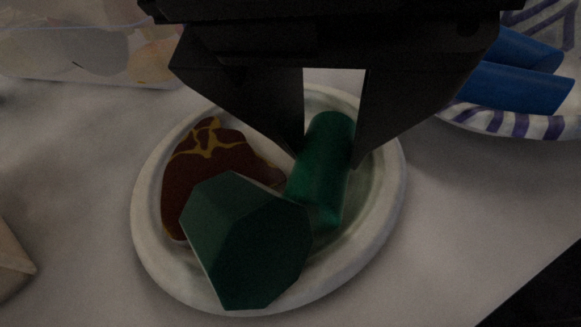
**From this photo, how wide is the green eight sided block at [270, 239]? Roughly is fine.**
about 4 centimeters

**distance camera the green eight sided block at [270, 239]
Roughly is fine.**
about 8 centimeters

